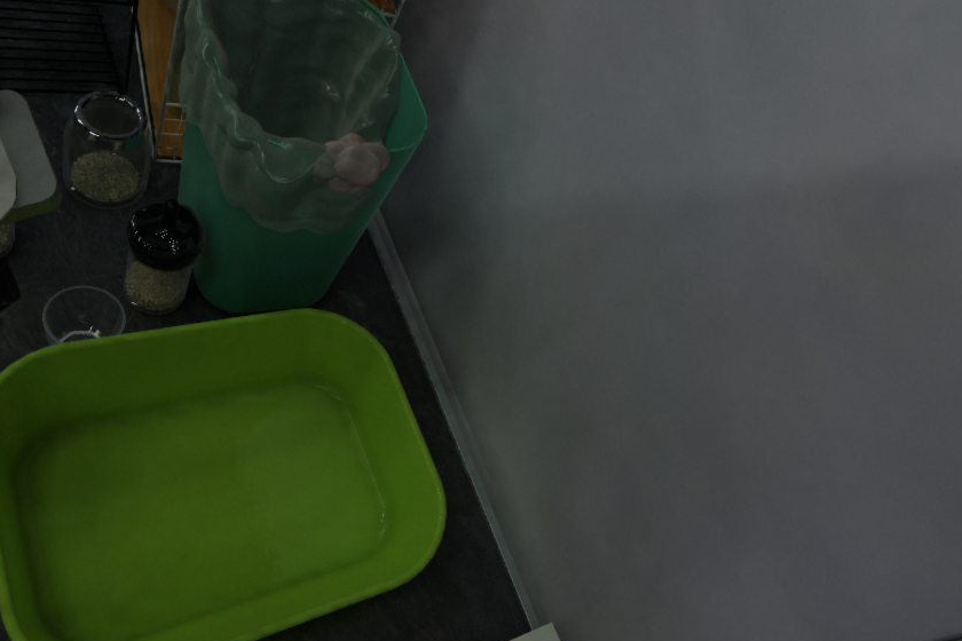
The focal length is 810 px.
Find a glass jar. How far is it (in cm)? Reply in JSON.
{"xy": [100, 171], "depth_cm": 79.9}
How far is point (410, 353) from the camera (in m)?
0.922
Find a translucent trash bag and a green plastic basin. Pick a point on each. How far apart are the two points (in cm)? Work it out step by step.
Translucent trash bag: pixel (341, 173), depth ≈ 66.0 cm
Green plastic basin: pixel (228, 530), depth ≈ 73.5 cm
Difference across the image ≈ 33.0 cm
Depth difference = 73.5 − 66.0 = 7.5 cm
Distance = √(difference across the image² + depth difference²) = √(33.0² + 7.5²) = 33.8 cm
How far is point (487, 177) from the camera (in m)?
0.835
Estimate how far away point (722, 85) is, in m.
0.578
